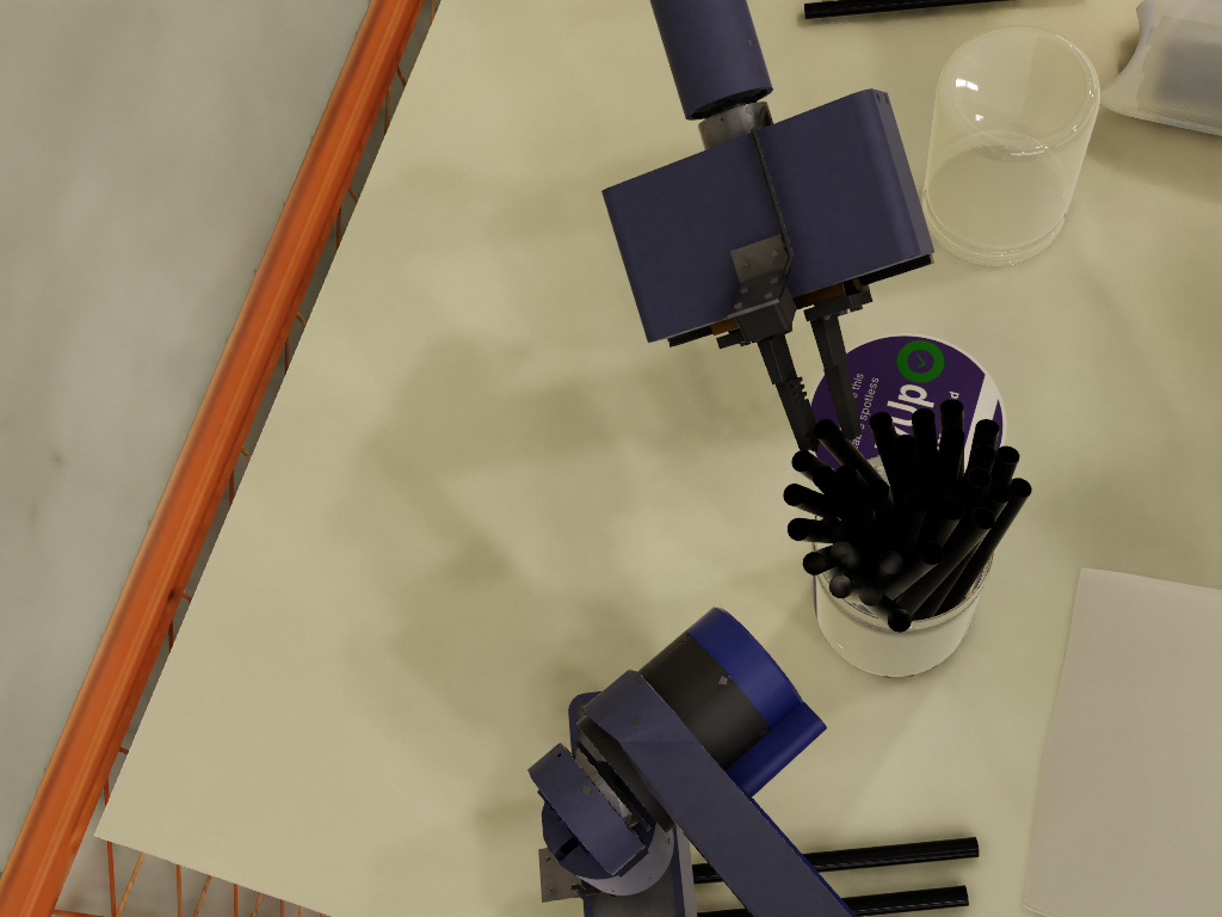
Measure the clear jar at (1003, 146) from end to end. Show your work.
Physical span ~ 15.6 cm
Edge pixels: (969, 262), (1038, 27)
Span in the image = sqrt((1038 - 969)**2 + (262 - 27)**2) = 245 px
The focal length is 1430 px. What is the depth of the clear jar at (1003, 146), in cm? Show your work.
Depth = focal length * physical span / span in the image = 1430 * 15.6 / 245 = 91.1 cm
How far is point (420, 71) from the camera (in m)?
1.066
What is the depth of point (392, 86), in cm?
116.3
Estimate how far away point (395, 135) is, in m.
1.049
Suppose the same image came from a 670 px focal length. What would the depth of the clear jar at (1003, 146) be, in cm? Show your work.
Depth = focal length * physical span / span in the image = 670 * 15.6 / 245 = 42.7 cm
